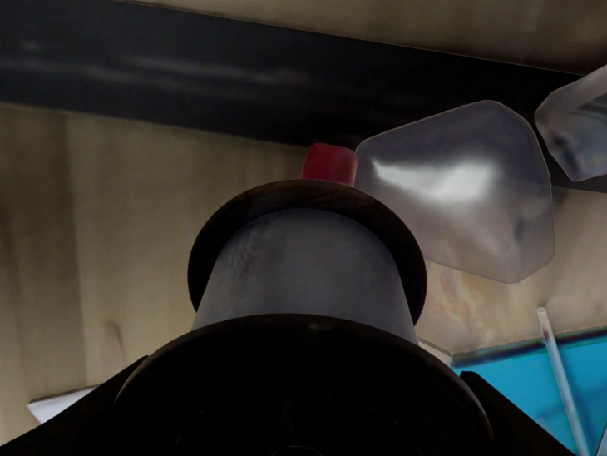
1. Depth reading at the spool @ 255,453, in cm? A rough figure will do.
approx. 9 centimetres
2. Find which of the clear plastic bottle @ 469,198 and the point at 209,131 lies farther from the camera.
the point at 209,131
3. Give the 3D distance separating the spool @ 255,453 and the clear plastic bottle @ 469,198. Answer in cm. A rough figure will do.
approx. 12 centimetres
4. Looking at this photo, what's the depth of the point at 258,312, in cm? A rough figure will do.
approx. 9 centimetres
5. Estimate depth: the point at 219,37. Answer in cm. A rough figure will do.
approx. 19 centimetres
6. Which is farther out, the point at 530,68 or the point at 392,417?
the point at 530,68
